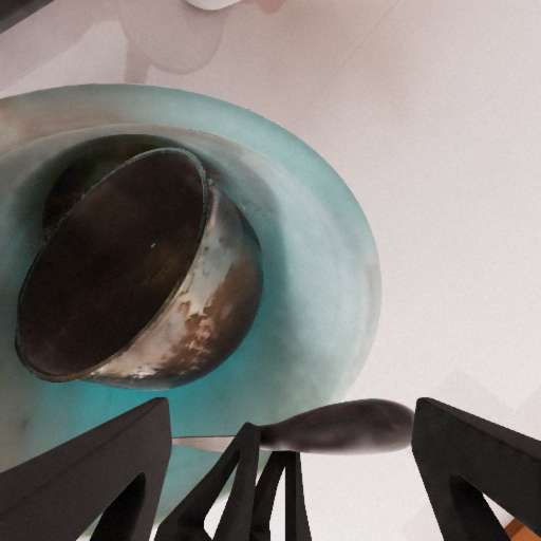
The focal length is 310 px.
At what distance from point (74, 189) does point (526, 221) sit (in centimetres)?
105.7

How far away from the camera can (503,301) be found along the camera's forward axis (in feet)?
3.229

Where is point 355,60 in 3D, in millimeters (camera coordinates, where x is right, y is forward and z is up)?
(133, 484, 328)

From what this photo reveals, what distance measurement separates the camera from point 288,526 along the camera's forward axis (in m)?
0.170

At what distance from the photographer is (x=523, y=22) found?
1.891ft

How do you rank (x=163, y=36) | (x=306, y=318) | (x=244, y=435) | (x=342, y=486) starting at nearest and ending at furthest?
(x=244, y=435), (x=306, y=318), (x=163, y=36), (x=342, y=486)

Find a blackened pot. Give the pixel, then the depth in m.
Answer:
[190, 318], 0.264 m

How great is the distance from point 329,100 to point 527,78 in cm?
47.5

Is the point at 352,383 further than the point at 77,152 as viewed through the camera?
No

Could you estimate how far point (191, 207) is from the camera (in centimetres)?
44.3

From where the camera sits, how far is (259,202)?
37.0 centimetres

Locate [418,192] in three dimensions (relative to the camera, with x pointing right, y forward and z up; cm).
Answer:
(31.2, 65.1, 16.3)

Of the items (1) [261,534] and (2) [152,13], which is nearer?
(1) [261,534]

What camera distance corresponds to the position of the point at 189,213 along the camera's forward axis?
0.454 metres

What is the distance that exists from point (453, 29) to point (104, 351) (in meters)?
0.747

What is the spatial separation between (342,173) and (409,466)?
1255 mm

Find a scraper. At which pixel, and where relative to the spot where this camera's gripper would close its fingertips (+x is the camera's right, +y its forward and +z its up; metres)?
[395, 423], offset (0.045, 0.053, -0.026)

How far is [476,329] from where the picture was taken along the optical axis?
989 millimetres

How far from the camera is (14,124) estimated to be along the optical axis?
129 mm
